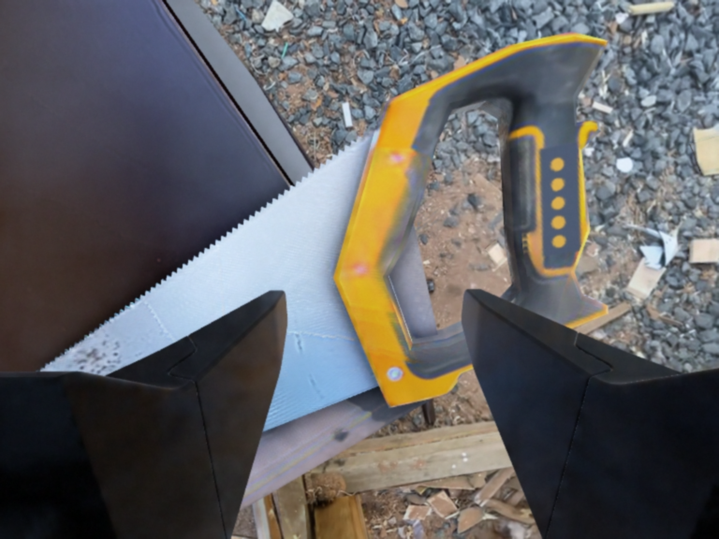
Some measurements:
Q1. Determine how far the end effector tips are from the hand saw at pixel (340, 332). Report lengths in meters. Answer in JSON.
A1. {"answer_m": 0.110}

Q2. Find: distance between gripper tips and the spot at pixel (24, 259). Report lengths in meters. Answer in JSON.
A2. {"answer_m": 0.224}

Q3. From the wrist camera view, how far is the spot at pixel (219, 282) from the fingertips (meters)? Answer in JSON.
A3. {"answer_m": 0.131}

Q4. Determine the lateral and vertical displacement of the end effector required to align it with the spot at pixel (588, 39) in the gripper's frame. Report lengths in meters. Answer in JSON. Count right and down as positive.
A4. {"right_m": 0.098, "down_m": -0.077}

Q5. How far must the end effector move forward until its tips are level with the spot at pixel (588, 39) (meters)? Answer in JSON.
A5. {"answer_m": 0.104}

